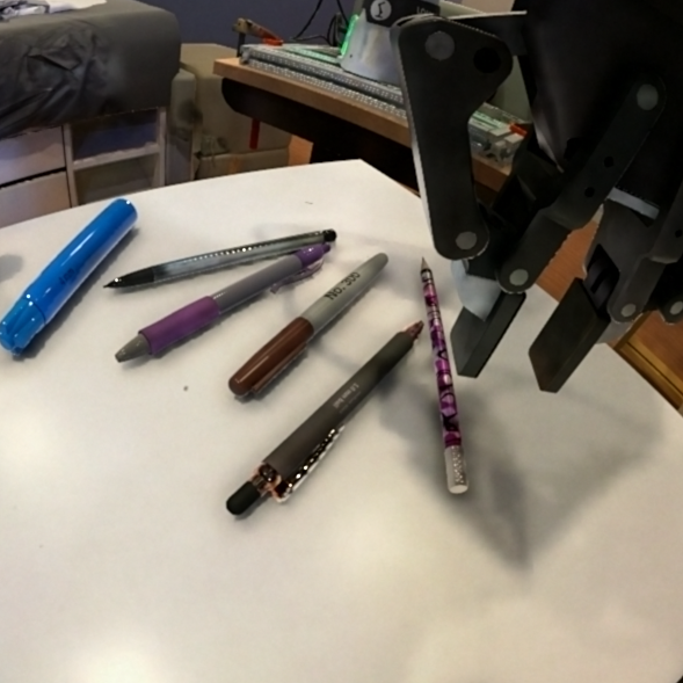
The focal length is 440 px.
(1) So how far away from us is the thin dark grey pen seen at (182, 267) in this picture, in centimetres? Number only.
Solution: 21.9
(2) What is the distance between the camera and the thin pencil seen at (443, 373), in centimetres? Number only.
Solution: 20.6
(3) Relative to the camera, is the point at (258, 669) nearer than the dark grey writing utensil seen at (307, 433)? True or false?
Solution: True.
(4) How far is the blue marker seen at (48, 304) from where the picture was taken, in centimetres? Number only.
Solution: 17.1
